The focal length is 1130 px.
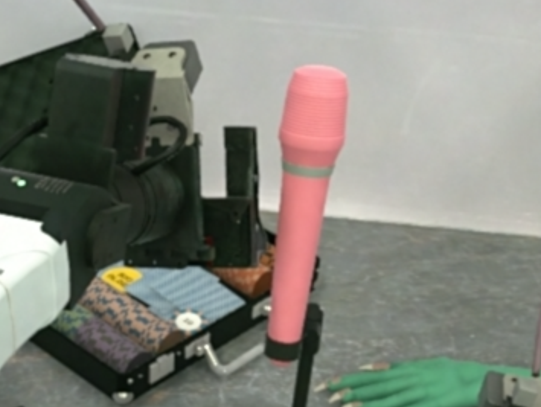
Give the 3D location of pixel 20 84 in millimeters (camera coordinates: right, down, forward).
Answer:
(-274, -130, 1239)

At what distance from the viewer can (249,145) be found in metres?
0.787

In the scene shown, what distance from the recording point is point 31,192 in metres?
0.624

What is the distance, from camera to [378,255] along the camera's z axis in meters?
1.339

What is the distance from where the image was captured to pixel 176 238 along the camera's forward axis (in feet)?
2.590

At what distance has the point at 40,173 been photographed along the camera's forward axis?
681 mm

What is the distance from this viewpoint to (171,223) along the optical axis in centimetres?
77.5

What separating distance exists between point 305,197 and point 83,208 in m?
0.223

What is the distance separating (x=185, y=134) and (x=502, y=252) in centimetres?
71.7

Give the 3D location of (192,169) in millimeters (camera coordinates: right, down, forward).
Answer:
(-54, -23, 780)

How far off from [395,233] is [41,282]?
0.841m

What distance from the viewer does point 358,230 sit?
1.383 m

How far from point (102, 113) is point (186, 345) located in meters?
0.487

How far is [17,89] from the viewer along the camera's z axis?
4.042 feet

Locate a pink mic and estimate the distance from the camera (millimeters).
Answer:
(300,189), 799 millimeters
